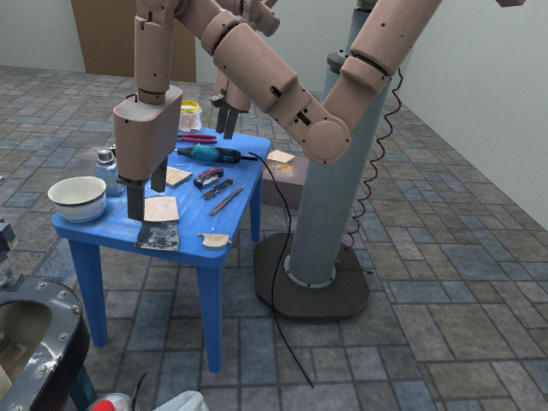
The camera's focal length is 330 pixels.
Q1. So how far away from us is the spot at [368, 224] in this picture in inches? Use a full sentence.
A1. Measured from the camera, the spot at [368, 224] is 67.3 in away.

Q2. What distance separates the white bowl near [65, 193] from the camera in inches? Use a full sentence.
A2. The white bowl near [65, 193] has a depth from the camera of 31.4 in.

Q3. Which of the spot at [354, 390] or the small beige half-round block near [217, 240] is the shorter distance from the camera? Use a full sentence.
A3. Of the spot at [354, 390] and the small beige half-round block near [217, 240], the lower depth value goes to the small beige half-round block near [217, 240].

